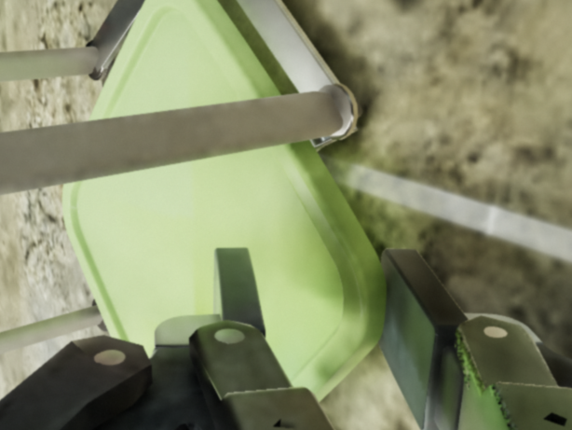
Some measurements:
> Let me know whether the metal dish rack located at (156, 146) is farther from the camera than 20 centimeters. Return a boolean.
False
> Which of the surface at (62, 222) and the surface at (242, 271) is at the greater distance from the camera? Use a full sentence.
Measured from the camera, the farther of the surface at (62, 222) and the surface at (242, 271) is the surface at (62, 222).
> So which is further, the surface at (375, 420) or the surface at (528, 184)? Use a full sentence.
Ranking the surface at (375, 420) and the surface at (528, 184) by depth, the farther comes out as the surface at (375, 420).
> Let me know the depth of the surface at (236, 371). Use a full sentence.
In this image, the depth of the surface at (236, 371) is roughly 11.6 centimeters.
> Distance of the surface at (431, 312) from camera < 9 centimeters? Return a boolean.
False
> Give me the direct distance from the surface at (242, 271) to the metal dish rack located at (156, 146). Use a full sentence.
The actual distance between the surface at (242, 271) and the metal dish rack located at (156, 146) is close to 3.0 centimeters.
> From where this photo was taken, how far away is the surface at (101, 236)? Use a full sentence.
The camera is separated from the surface at (101, 236) by 25.4 centimeters.
